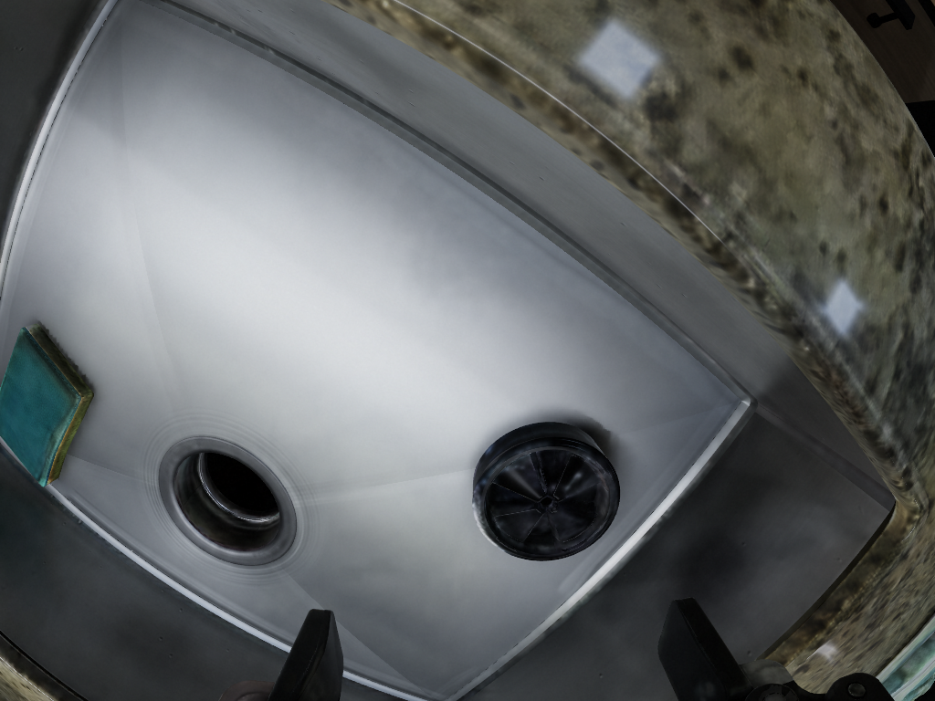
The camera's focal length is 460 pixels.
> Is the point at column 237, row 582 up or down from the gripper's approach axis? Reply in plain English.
Move the gripper down.
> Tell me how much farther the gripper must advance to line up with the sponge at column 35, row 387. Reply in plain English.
About 11.8 cm, forward only.
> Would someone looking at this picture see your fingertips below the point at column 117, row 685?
No.
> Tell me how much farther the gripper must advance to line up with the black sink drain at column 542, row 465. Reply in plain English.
About 14.7 cm, forward only.
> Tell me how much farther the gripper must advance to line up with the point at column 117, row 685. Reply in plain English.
About 5.0 cm, forward only.
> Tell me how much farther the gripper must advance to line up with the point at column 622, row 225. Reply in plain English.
About 3.3 cm, forward only.
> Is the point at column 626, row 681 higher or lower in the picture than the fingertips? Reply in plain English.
The point at column 626, row 681 is lower in the picture.
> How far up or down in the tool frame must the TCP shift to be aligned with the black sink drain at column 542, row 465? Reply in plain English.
It's 1.6 cm down.
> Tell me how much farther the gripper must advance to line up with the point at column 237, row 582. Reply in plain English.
About 16.8 cm, forward only.
